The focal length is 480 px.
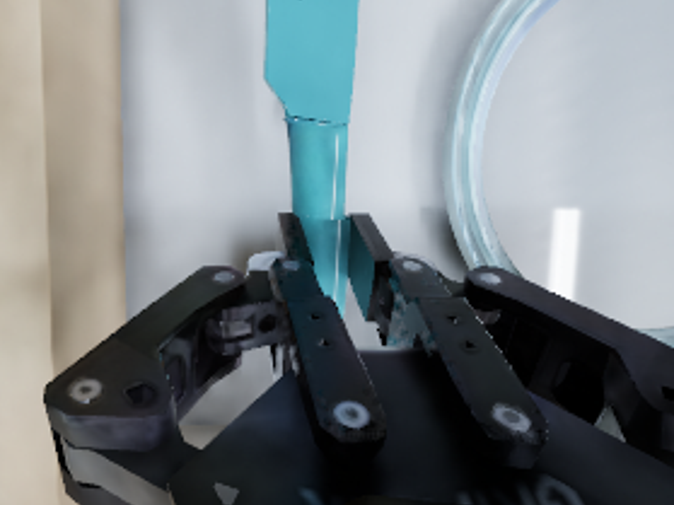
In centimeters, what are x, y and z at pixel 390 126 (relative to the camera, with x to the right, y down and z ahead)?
(2.0, -5.2, 20.7)

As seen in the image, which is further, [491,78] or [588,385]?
[491,78]

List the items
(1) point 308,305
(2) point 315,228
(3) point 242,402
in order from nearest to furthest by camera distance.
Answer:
(1) point 308,305, (2) point 315,228, (3) point 242,402

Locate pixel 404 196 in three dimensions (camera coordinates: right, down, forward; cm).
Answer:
(2.6, -2.3, 21.2)

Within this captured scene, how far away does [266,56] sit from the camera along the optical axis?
0.150 metres

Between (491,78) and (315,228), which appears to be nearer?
(315,228)

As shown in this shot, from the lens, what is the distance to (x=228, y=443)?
7.9 cm

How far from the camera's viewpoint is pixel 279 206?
200 millimetres

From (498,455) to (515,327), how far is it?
0.195ft

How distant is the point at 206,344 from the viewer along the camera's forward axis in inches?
5.08

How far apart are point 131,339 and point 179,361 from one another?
0.044 ft

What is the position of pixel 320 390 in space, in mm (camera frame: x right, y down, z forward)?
(-3, 23, 82)

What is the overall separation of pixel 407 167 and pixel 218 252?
0.283 feet

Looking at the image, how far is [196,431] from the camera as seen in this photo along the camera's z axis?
197 millimetres

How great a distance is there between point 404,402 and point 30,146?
0.329ft

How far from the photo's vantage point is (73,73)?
4.87 inches

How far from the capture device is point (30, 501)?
0.364 feet

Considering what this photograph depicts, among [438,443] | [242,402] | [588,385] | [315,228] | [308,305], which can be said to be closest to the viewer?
[438,443]

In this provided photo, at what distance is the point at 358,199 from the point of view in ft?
0.680

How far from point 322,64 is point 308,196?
0.042 meters

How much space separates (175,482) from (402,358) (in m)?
0.053

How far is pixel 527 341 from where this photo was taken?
0.438 ft

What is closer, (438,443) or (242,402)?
(438,443)
